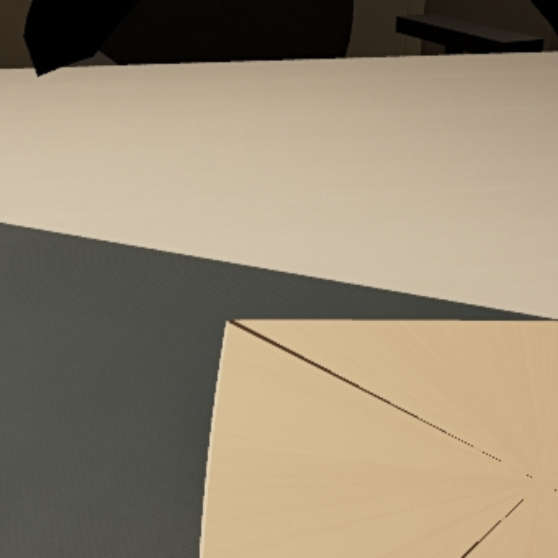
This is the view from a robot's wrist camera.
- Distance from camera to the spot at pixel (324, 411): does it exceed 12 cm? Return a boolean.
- False
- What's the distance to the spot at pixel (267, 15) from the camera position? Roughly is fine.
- Maybe 126 cm.
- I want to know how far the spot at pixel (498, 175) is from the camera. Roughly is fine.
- I'd estimate 27 cm.
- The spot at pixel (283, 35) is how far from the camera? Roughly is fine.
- Close to 128 cm.
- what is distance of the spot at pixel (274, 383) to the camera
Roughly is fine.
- The spot at pixel (274, 383) sits about 9 cm away.
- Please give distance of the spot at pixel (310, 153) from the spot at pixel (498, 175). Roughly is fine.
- roughly 7 cm
